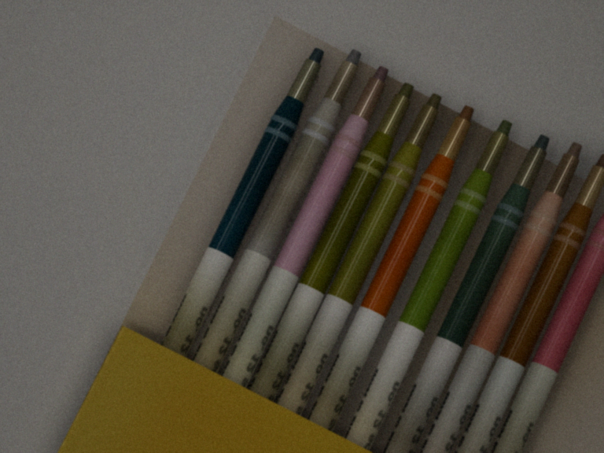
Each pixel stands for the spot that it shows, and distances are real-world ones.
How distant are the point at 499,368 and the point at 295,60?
9.6cm

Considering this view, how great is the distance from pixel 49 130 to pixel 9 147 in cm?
1.1

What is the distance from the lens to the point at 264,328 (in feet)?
1.877

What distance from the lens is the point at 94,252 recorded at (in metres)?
0.582

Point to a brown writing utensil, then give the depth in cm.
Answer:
[565,257], 57.6 cm

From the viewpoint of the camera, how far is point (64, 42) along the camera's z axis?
59.0 cm

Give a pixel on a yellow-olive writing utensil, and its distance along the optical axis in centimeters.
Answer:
(406,169), 57.9 centimeters

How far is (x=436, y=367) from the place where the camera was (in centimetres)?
57.1

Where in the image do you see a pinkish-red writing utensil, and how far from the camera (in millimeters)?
[581,288], 575 millimeters

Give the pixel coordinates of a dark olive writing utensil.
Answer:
(305, 303)

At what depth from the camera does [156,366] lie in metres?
0.566

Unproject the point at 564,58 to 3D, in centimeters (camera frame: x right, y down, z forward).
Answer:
(6.8, -4.4, 59.2)

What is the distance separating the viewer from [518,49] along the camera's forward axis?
592 mm

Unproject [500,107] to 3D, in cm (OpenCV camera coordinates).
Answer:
(5.1, -3.1, 58.9)

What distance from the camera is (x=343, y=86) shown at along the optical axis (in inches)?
22.97

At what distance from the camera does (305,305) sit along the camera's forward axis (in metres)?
0.573

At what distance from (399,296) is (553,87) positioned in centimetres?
6.8

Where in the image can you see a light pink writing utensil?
(272, 292)

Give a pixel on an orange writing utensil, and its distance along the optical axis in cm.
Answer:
(429,182), 57.9 cm

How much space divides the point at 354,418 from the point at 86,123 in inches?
4.05
